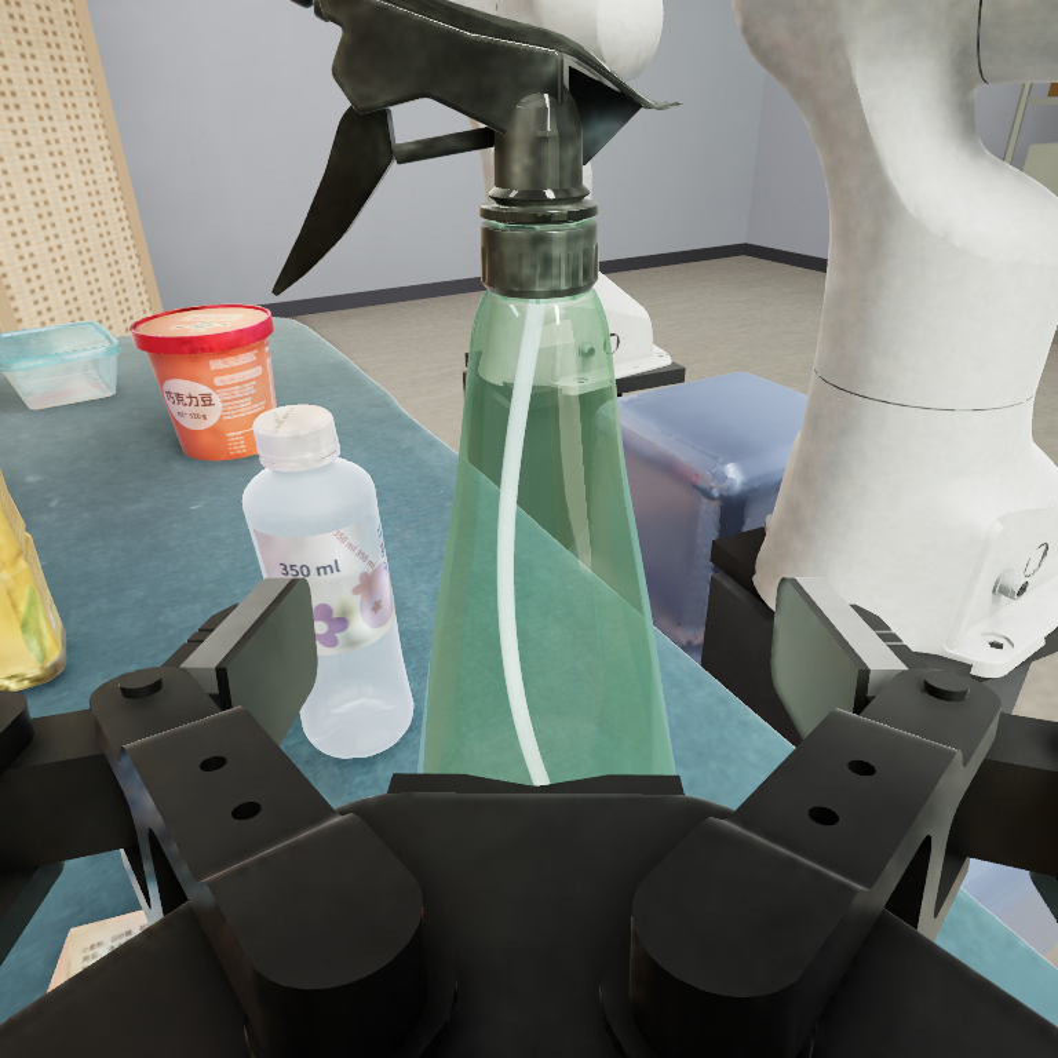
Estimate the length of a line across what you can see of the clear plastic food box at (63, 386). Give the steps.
Real size ~ 4.5 cm
Edge pixels: (60, 363), (66, 403)
Size in pixels = sqrt((66 - 60)**2 + (403 - 363)**2) = 40 px
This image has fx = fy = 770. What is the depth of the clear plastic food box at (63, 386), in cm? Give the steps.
Distance = focal length * real size / size in pixels = 770 * 4.5 / 40 = 86.6 cm
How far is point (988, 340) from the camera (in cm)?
35.6
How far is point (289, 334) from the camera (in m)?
1.077
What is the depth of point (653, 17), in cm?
65.2
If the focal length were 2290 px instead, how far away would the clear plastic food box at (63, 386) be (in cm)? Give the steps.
Distance = focal length * real size / size in pixels = 2290 * 4.5 / 40 = 257.6 cm
